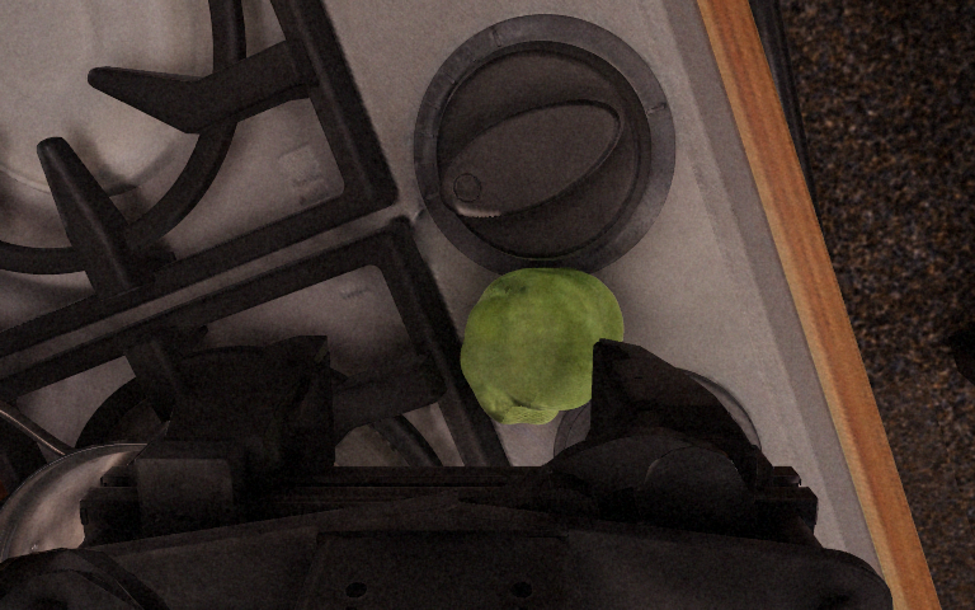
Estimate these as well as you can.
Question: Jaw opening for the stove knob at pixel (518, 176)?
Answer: 1.8 inches

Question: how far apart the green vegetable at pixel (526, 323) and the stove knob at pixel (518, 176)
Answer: 1.2 inches

